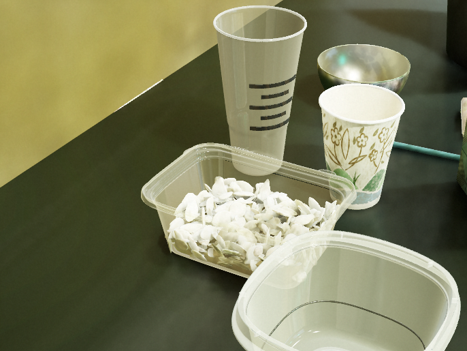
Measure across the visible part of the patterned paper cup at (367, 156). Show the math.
Real span ≈ 13.1 cm
Edges: (359, 83), (373, 205)
Apparent span = √((373 - 359)² + (205 - 83)²) = 123 px
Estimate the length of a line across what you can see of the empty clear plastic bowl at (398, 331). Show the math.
Real span ≈ 16.9 cm
Edges: (232, 311), (460, 311)
Apparent span = 460 - 232 = 228 px
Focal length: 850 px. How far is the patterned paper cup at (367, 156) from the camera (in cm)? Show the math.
Distance = focal length · real span / apparent span = 850 · 13.1 / 123 = 90.5 cm
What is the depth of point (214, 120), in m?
1.070
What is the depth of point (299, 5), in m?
1.423
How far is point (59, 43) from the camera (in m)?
0.965
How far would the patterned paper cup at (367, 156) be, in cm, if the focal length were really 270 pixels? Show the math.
Distance = focal length · real span / apparent span = 270 · 13.1 / 123 = 28.8 cm
